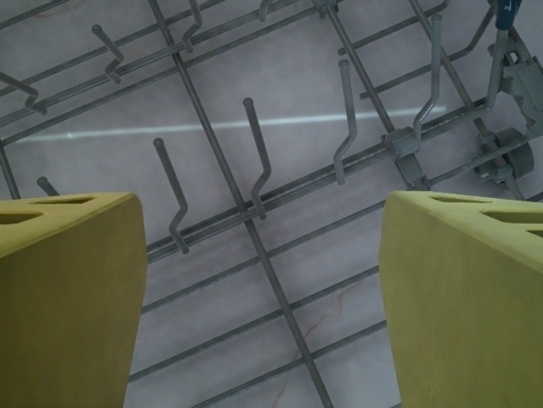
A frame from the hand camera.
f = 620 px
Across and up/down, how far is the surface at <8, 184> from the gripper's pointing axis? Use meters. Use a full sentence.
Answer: To line the gripper up with the surface at <8, 184> in its own frame, it should move 0.139 m to the left and 0.101 m down.
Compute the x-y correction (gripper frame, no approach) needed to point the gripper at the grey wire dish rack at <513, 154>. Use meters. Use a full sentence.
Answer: The alignment correction needed for the grey wire dish rack at <513, 154> in the tool frame is 0.129 m to the right and 0.084 m down.
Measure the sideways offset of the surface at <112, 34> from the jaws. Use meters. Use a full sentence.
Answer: The off-center distance of the surface at <112, 34> from the gripper centerline is 0.099 m to the left.
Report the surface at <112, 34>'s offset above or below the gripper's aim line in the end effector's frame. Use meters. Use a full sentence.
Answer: The up/down move of the end effector in its own frame that lines it up with the surface at <112, 34> is 0.044 m down.
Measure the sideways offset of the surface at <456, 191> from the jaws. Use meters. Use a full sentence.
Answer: The off-center distance of the surface at <456, 191> from the gripper centerline is 0.108 m to the right.
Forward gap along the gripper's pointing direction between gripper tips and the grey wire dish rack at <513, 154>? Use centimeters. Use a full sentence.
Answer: The fingertips would come level with the grey wire dish rack at <513, 154> after a forward move of 21.9 cm.
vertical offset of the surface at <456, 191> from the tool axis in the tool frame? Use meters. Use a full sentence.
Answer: For the arm to point straight at the surface at <456, 191>, its up/down shift in gripper coordinates is 0.115 m down.
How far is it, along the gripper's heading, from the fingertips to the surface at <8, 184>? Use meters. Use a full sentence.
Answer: Moving straight along its axis, the tool tip reaches the level of the surface at <8, 184> after 0.217 m.
